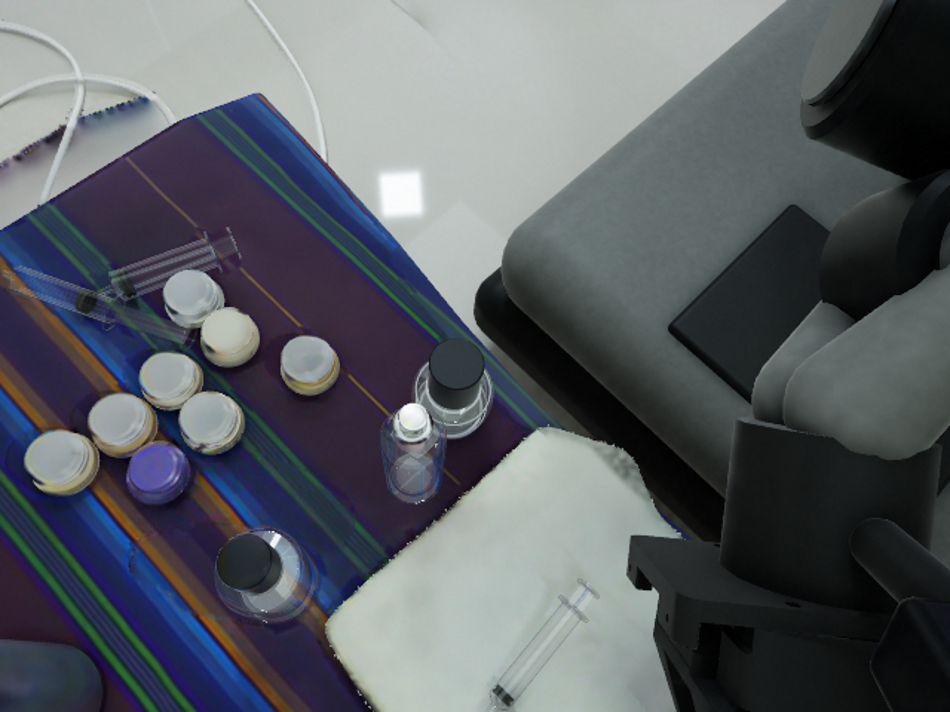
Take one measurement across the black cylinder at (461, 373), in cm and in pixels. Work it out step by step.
Real size ≈ 2.7 cm
Edges: (427, 373), (482, 373)
Size in pixels = 482 - 427 = 55 px
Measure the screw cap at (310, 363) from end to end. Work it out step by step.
Real size ≈ 3.5 cm
Edges: (310, 335), (310, 396)
Size in pixels = 396 - 335 = 61 px
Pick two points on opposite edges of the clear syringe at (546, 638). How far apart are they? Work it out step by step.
Real size ≈ 7.5 cm
Edges: (491, 700), (592, 587)
Size in pixels = √((592 - 491)² + (700 - 587)²) = 152 px
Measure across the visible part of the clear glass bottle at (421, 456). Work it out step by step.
Real size ≈ 2.9 cm
Edges: (381, 456), (444, 456)
Size in pixels = 444 - 381 = 63 px
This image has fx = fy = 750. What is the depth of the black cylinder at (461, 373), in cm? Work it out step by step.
Depth = focal length · real size / size in pixels = 750 · 2.7 / 55 = 36.8 cm
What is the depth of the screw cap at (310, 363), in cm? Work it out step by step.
Depth = focal length · real size / size in pixels = 750 · 3.5 / 61 = 43.0 cm
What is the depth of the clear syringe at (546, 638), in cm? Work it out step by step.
Depth = focal length · real size / size in pixels = 750 · 7.5 / 152 = 37.0 cm
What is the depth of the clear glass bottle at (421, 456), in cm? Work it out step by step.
Depth = focal length · real size / size in pixels = 750 · 2.9 / 63 = 34.5 cm
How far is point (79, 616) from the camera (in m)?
0.378
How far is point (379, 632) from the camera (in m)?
0.378
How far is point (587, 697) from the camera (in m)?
0.373
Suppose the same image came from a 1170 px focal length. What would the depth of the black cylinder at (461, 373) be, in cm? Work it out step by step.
Depth = focal length · real size / size in pixels = 1170 · 2.7 / 55 = 57.4 cm
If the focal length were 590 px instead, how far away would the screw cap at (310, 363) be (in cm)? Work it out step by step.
Depth = focal length · real size / size in pixels = 590 · 3.5 / 61 = 33.9 cm
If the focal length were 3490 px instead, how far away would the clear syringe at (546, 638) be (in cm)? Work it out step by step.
Depth = focal length · real size / size in pixels = 3490 · 7.5 / 152 = 172.2 cm
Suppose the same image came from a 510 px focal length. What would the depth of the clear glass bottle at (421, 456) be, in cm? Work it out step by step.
Depth = focal length · real size / size in pixels = 510 · 2.9 / 63 = 23.5 cm
